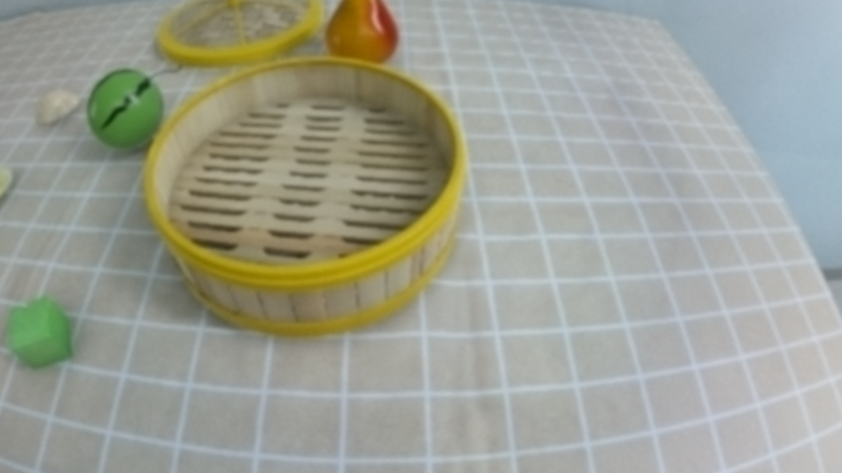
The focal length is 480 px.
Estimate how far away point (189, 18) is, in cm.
54.2
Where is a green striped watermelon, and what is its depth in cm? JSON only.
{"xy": [110, 119], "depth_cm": 35.2}
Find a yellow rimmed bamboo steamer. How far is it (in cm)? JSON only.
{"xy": [325, 288], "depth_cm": 24.6}
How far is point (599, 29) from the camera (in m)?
0.600
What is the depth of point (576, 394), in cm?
25.3
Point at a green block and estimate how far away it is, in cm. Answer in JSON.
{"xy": [34, 327], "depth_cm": 23.7}
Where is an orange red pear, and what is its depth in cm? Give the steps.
Location: (362, 29)
Edge pixels: (333, 11), (397, 22)
Size in the image = sqrt((397 - 333)^2 + (22 - 11)^2) = 65 px
Actual size: about 6.5 cm
Depth = focal length * actual size / size in the image = 480 * 6.5 / 65 = 48.0 cm
